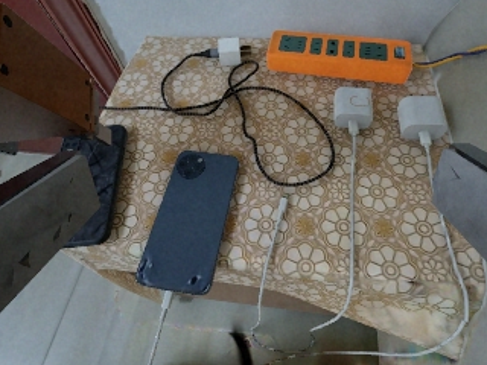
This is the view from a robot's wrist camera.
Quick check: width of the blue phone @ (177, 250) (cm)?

Roughly 7.2 cm.

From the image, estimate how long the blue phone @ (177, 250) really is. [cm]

Maybe 14.5 cm.

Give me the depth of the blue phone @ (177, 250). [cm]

Around 28.0 cm.

